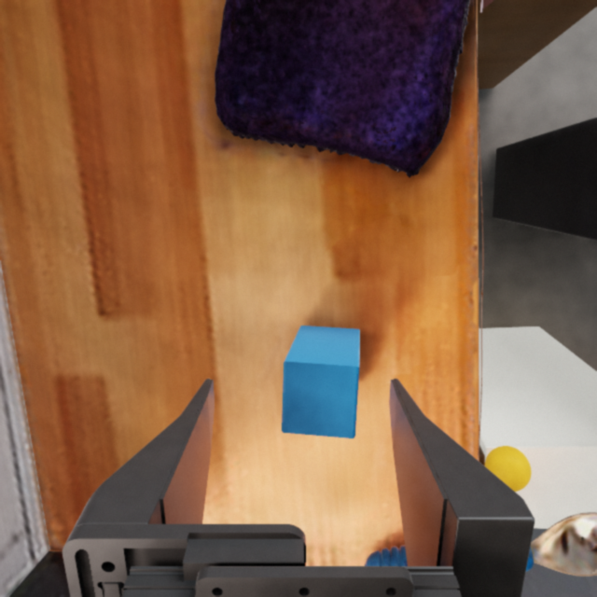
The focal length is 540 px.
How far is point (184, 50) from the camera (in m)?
0.25
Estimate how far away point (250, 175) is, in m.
0.26
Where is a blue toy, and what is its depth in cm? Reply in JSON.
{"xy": [326, 355], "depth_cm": 22.4}
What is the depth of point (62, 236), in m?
0.28
